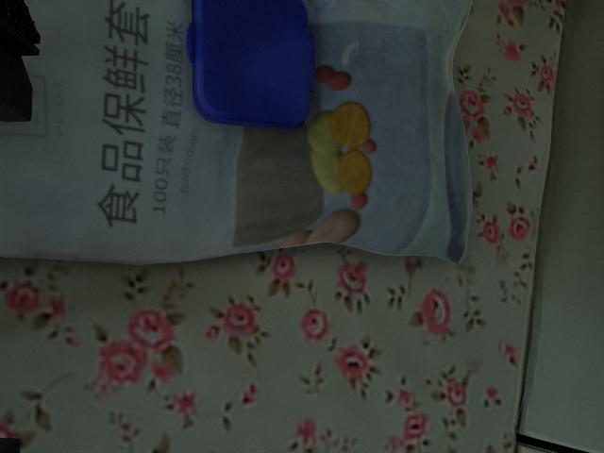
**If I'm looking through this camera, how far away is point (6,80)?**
16.0 centimeters.

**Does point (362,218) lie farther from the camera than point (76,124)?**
Yes.

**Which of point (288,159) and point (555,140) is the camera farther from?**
Point (555,140).

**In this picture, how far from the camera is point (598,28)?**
48.1 centimeters.

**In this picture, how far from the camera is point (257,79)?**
32.4 centimeters.

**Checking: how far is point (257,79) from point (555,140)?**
26.6 centimeters.

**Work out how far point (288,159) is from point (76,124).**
10.2 centimeters.

